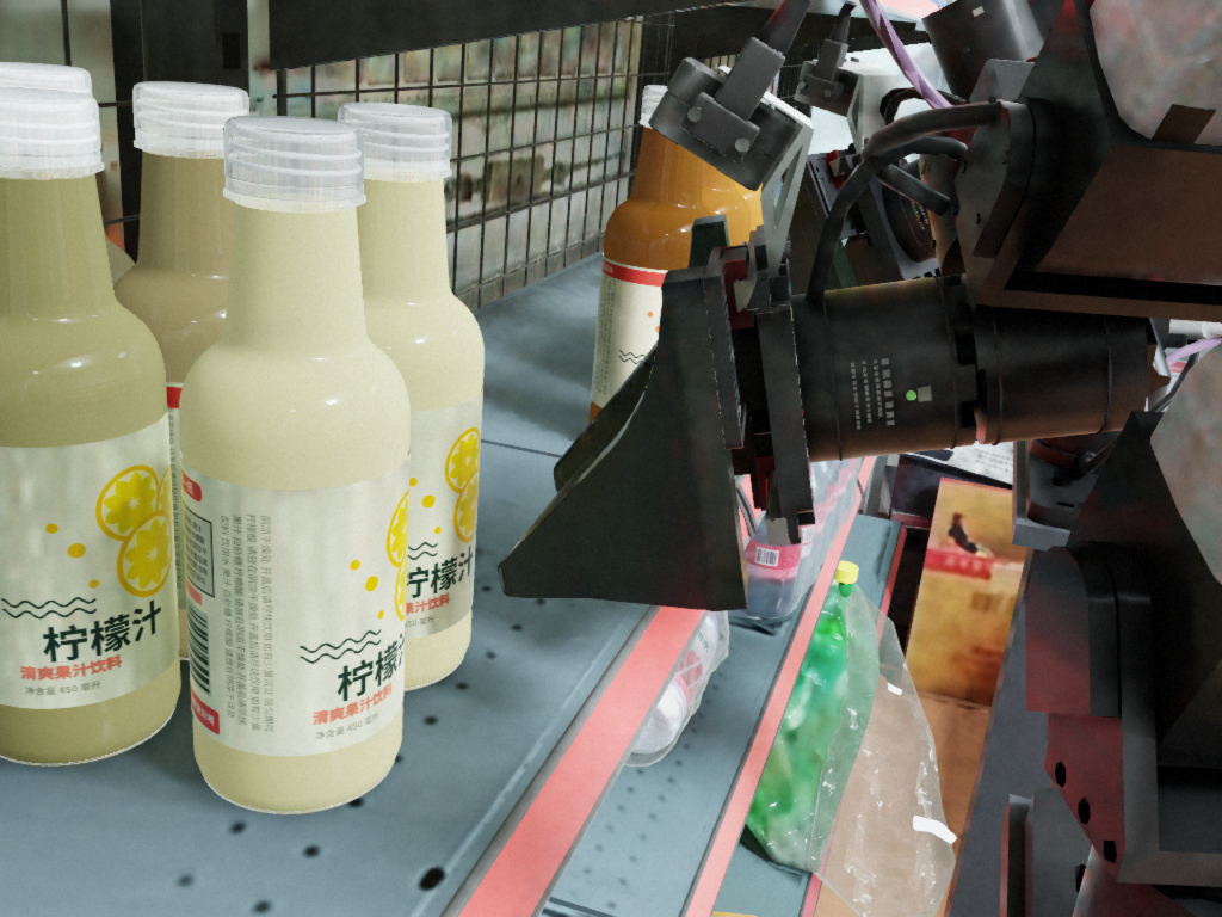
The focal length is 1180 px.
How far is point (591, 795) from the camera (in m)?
0.404
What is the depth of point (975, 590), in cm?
210.0
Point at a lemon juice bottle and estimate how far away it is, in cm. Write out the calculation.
Position in the image: (302, 728)
Edge pixels: (294, 187), (294, 814)
Size in pixels = 814 − 187 = 627 px
True size ≈ 18.1 cm
Depth = focal length × true size / size in pixels = 1180 × 18.1 / 627 = 34.1 cm
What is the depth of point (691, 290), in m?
0.324
